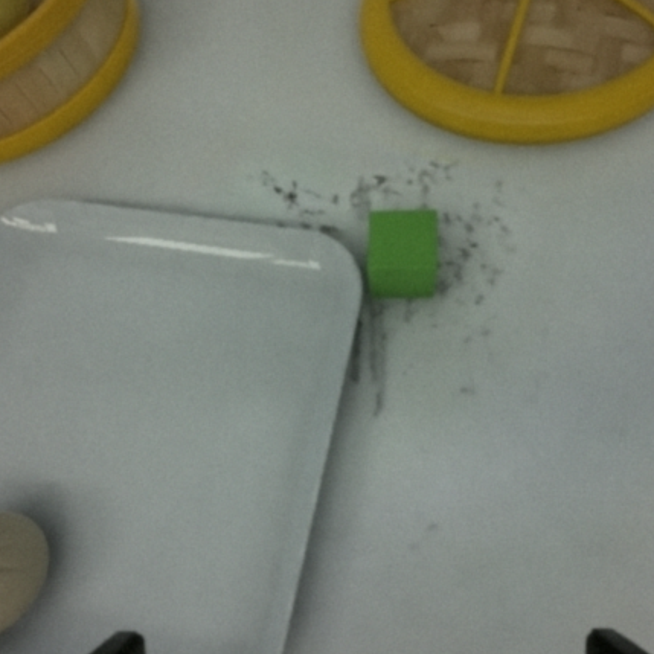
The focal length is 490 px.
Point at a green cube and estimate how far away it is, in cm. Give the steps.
Position in the image: (407, 258)
Edge pixels: (402, 210), (402, 298)
Size in pixels = 298 - 210 = 88 px
Physical size ≈ 4.5 cm
Depth = focal length · physical size / size in pixels = 490 · 4.5 / 88 = 25.1 cm
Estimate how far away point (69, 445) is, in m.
0.254
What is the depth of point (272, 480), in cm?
23.6
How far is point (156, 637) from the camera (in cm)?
21.8
